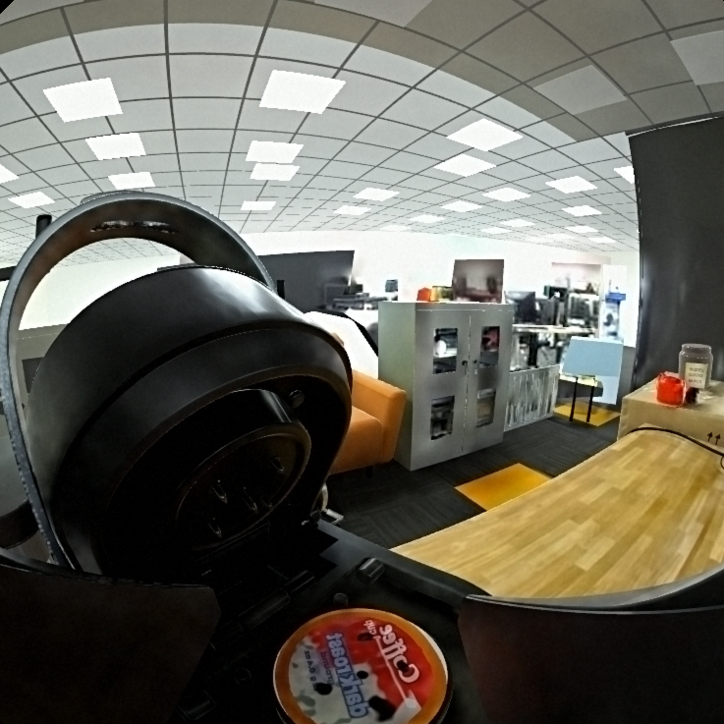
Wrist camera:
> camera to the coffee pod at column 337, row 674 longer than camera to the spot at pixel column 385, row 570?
no
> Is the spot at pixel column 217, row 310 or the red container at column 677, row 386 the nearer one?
the spot at pixel column 217, row 310
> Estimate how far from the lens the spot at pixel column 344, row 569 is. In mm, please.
129mm
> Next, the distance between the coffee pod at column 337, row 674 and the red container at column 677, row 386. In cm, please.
132.6cm
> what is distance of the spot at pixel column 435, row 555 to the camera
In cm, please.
47.8cm
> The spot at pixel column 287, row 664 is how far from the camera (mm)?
75mm
